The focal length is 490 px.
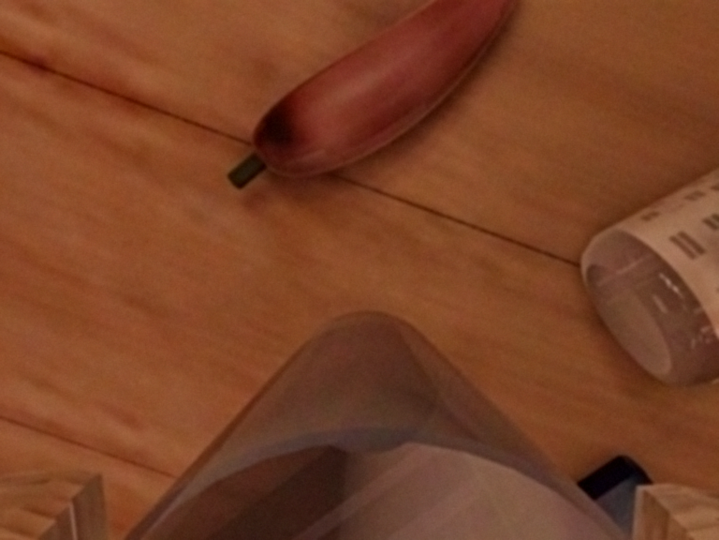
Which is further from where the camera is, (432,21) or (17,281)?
(17,281)

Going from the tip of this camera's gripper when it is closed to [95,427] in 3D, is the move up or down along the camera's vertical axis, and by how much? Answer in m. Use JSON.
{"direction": "down", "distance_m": 0.027}

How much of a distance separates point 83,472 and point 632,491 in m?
0.216

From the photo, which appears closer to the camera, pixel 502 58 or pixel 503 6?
pixel 503 6

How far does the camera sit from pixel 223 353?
222 millimetres

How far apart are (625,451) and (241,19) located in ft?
0.843

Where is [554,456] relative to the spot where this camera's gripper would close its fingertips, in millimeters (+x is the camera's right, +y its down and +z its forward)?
(88, 40, 133)

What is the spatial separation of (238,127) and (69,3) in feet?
0.282

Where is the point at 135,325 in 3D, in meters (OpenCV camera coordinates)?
(-0.101, 0.025, 0.221)

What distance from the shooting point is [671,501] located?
2.79 inches

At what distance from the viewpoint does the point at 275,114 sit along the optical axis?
0.180 m

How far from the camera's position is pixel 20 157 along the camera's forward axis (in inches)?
8.38

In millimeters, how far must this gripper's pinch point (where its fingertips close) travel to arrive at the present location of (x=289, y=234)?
141

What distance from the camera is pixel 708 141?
21.0 cm

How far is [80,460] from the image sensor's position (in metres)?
0.229

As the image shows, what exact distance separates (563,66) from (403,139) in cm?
7.3

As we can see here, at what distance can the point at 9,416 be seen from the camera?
22.6 cm

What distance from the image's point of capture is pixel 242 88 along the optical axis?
20.9cm

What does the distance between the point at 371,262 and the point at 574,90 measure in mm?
113

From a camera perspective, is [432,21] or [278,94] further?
[278,94]

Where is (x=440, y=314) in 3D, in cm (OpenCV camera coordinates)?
(3.6, 2.0, 21.9)

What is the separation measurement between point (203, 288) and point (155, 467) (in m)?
0.088

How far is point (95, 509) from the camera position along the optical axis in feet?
0.252

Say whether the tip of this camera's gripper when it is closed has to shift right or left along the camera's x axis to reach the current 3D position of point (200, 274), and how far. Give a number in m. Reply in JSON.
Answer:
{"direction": "left", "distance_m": 0.073}

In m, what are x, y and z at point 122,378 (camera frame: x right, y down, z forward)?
(-0.109, 0.049, 0.224)
